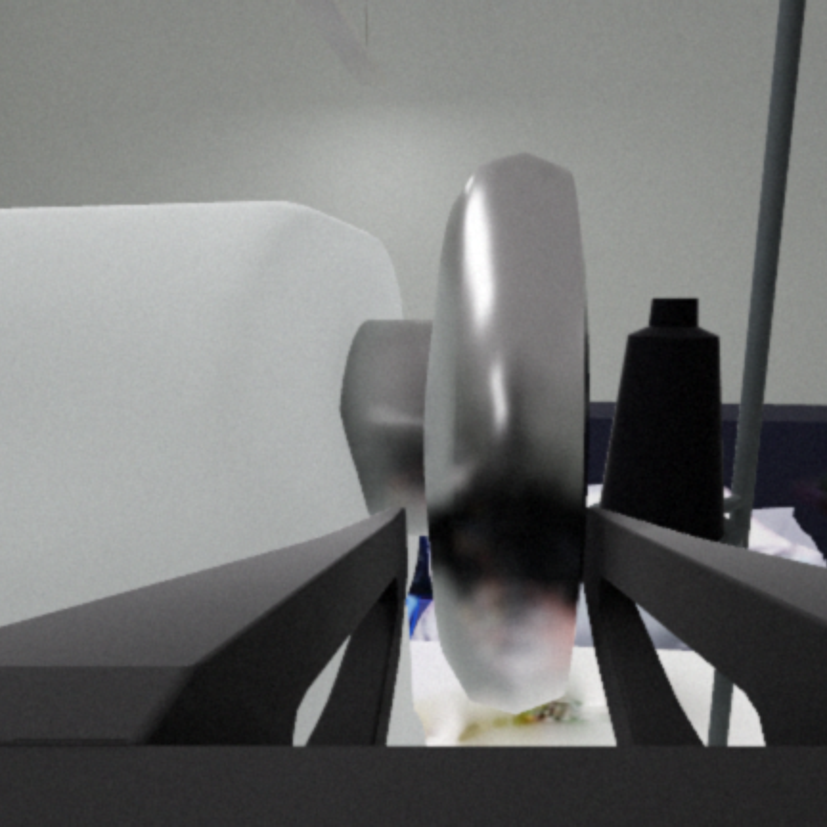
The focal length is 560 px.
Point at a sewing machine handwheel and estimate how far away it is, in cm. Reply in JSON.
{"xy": [477, 471], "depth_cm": 8.8}
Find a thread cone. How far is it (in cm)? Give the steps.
Position in the image: (669, 433)
Edges: (613, 420), (721, 420)
Span in the image = 721 - 613 = 108 px
True span ~ 5.6 cm
Depth = focal length * true span / span in the image = 560 * 5.6 / 108 = 29.0 cm
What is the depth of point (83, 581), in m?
0.095
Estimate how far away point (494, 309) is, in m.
0.090
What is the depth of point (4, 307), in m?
0.100
